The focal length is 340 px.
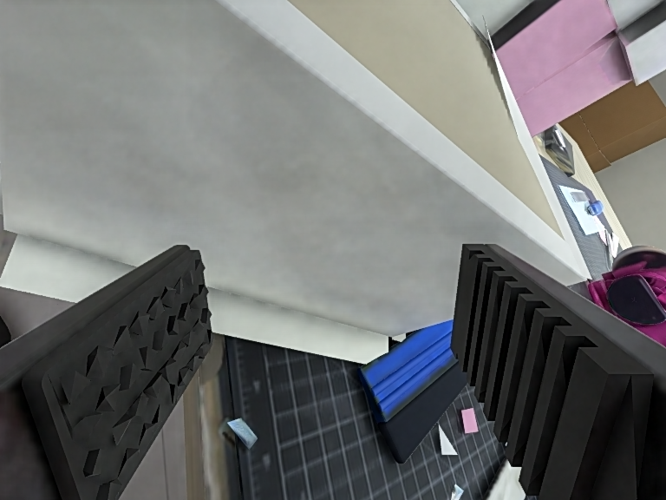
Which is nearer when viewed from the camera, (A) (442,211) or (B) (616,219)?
(A) (442,211)

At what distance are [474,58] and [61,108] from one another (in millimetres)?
159

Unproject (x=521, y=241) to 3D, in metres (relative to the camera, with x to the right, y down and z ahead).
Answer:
(0.055, -0.002, 0.098)

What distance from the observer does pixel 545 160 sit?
2.376 feet

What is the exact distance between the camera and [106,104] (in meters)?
0.060

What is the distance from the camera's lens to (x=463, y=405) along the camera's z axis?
206mm

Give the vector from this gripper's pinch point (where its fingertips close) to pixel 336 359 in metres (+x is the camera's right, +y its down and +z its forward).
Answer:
(0.001, 0.041, 0.087)

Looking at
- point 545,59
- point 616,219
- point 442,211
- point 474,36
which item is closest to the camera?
point 442,211

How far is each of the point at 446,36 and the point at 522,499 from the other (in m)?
0.248

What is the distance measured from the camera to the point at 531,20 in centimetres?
31.7

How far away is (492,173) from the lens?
0.098 m

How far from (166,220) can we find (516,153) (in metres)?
0.125

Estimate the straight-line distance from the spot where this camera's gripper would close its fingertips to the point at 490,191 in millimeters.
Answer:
51

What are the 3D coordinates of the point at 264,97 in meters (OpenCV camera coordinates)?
(-0.012, -0.026, 0.058)

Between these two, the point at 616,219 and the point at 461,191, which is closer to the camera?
the point at 461,191

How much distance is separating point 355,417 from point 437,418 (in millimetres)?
53

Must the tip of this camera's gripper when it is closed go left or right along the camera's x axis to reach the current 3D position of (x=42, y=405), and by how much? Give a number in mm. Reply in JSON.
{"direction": "left", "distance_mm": 29}

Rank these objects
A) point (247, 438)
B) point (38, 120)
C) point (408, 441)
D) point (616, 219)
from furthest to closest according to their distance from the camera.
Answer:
point (616, 219) > point (408, 441) > point (247, 438) > point (38, 120)

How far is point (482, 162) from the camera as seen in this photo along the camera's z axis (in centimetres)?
9.5

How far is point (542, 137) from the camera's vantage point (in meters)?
0.836

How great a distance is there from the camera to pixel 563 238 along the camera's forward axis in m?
0.123

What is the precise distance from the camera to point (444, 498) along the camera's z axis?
167 mm

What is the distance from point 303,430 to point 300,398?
0.48 inches

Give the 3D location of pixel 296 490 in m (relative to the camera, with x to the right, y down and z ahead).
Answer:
(-0.013, 0.088, 0.122)

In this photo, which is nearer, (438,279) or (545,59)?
(438,279)

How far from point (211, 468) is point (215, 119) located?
4.26 inches

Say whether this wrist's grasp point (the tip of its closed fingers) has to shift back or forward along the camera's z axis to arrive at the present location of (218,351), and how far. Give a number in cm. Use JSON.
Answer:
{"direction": "forward", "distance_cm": 5.5}
